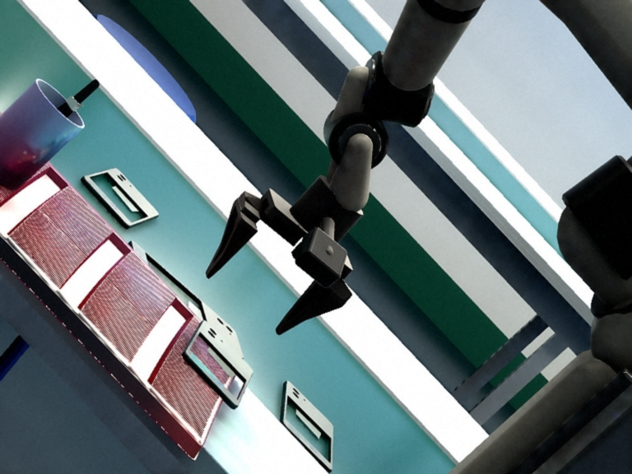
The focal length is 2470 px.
Q: what depth is the black utensil at pixel (64, 110) at
A: About 232 centimeters
Q: what depth is the red ribbed panel at pixel (78, 243) at
A: About 237 centimeters
Q: what depth is pixel (434, 400) at
A: About 327 centimeters
Q: what depth is pixel (344, 198) at
A: About 236 centimeters
